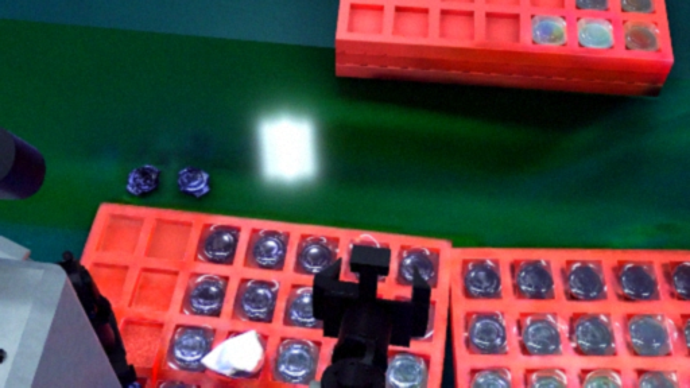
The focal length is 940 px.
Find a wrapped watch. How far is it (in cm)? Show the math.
Location: (484, 329)
Opposite edges: (467, 332), (514, 332)
Size in pixels = 514 - 467 = 47 px
Real size ≈ 6.1 cm
Depth = focal length × real size / size in pixels = 940 × 6.1 / 47 = 122.0 cm
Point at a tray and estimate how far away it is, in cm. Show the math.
Location: (465, 28)
Opposite edges: (335, 36), (669, 36)
Size in pixels = 669 - 335 = 334 px
Real size ≈ 52.2 cm
Depth = focal length × real size / size in pixels = 940 × 52.2 / 334 = 146.9 cm
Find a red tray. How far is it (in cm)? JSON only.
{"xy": [458, 311], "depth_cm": 127.3}
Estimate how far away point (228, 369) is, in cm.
121.7
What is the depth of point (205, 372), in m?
1.23
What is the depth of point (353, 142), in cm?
147.1
